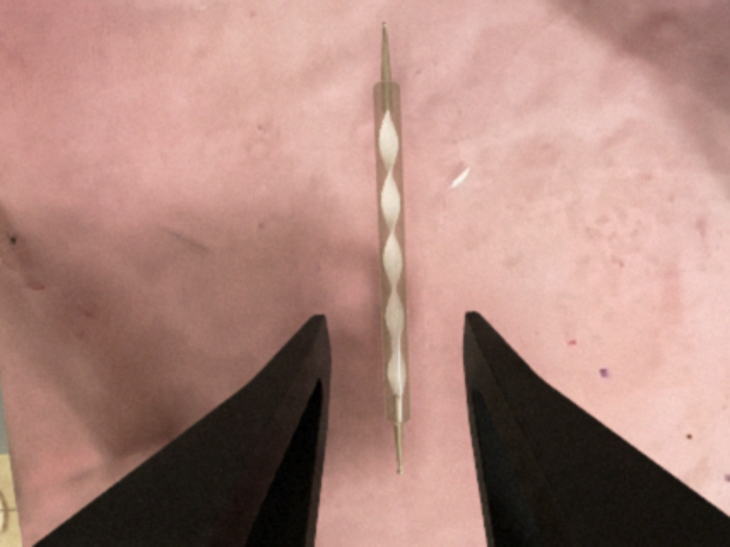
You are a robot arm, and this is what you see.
Measured from the camera, the closer of the spot at pixel (106, 486) and the spot at pixel (575, 17) is the spot at pixel (575, 17).
The segment joining the spot at pixel (252, 226) and the spot at pixel (665, 429) has a length of 0.138 m.
The distance between the lens and the spot at pixel (424, 423) is 0.149 m.
The spot at pixel (57, 356) has a depth from the camera of 0.158 m.
The distance separating the spot at pixel (575, 17) and the spot at pixel (424, 423) is roughly 0.125 m.
The Euclidean distance from the spot at pixel (11, 428) to the spot at pixel (106, 486) measures 0.035 m.
